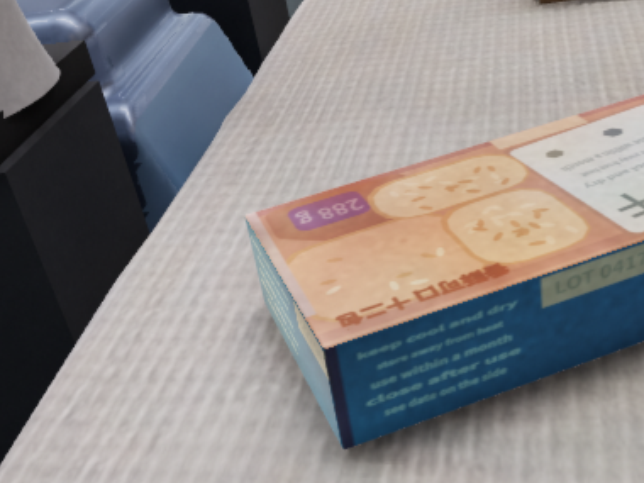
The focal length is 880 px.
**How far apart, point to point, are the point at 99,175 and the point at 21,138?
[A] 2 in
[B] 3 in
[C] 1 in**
B

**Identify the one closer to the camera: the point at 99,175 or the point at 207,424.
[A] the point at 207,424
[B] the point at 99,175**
A

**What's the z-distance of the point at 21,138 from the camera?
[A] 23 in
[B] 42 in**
A

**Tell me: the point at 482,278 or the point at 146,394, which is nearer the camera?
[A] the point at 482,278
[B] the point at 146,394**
A

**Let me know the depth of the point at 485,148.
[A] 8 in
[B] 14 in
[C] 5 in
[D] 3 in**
B

